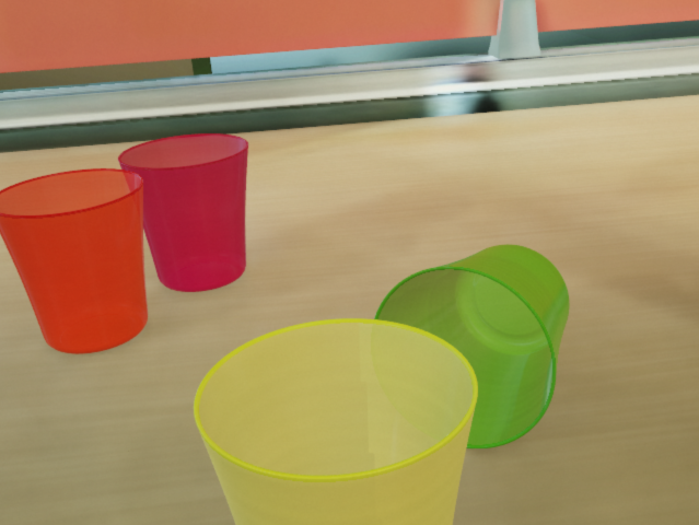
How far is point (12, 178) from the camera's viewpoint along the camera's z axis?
0.724 meters

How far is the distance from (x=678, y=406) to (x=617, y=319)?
0.079 metres

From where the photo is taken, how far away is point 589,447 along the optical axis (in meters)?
0.304

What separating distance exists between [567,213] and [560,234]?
0.041m

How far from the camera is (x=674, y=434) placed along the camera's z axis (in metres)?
0.308

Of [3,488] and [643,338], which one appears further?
[643,338]

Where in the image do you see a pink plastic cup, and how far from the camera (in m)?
[211, 225], 0.441 m

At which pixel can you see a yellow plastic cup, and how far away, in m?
(389, 455), 0.250 m

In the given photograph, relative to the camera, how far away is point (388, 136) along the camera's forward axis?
782 mm

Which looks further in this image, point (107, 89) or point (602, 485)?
point (107, 89)

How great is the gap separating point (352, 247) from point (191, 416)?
0.201 m

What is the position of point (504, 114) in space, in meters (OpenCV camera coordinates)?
(0.173, -0.166, 0.838)

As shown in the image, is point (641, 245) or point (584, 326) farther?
point (641, 245)

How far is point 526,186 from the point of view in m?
0.606

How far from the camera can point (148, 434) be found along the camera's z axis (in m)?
0.332

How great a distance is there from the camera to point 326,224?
1.823 feet

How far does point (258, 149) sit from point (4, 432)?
47.1cm

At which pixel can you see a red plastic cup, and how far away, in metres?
(74, 229), 0.362 metres

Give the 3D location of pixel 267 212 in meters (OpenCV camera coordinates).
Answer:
(-0.064, -0.039, 0.588)

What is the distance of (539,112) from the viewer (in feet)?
2.747
